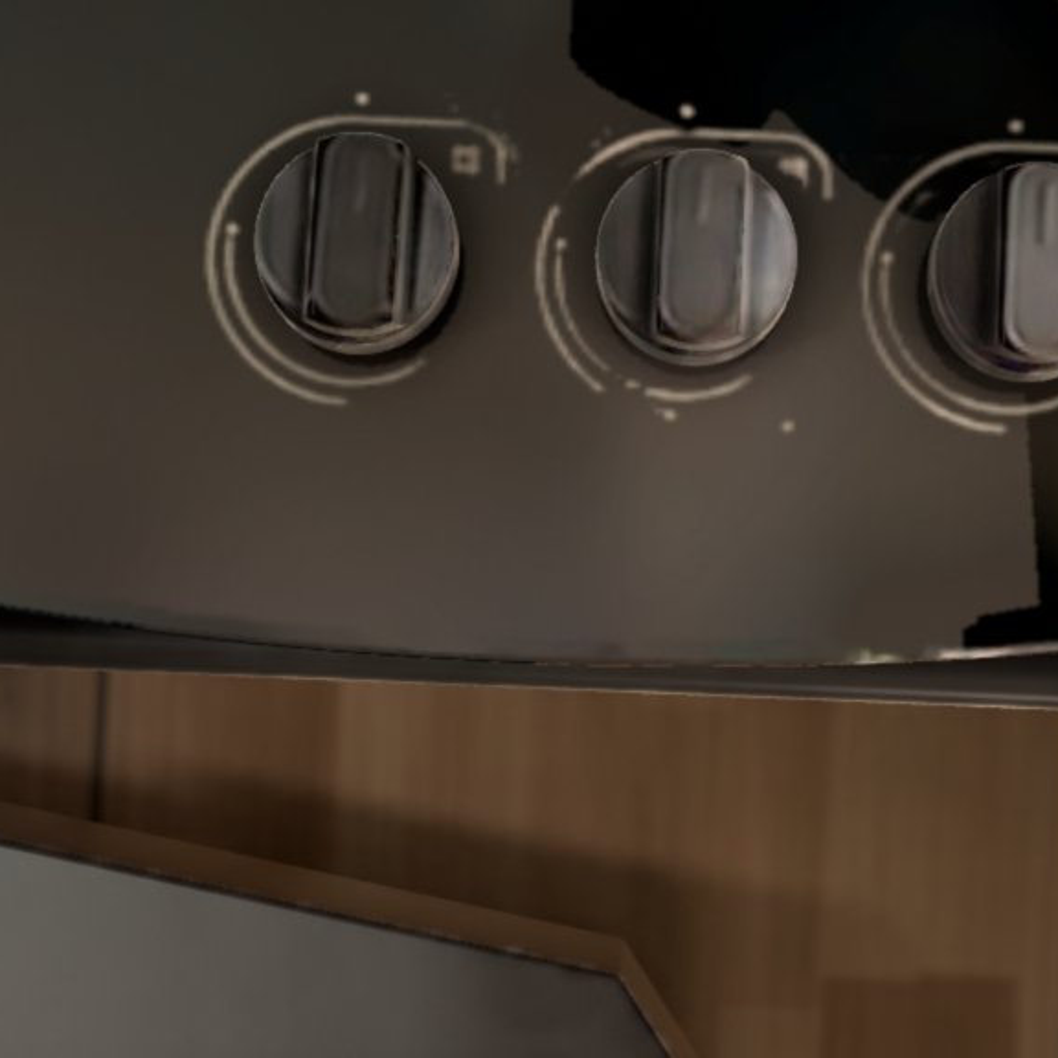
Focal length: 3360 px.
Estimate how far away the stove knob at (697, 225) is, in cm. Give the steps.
Real size ≈ 4.4 cm
Edges: (697, 149), (697, 365)
Size in the image = 365 - 149 = 216 px
Depth = focal length × real size / size in the image = 3360 × 4.4 / 216 = 68.4 cm
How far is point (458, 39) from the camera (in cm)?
68.8
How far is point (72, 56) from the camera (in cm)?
68.8
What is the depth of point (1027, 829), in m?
1.534
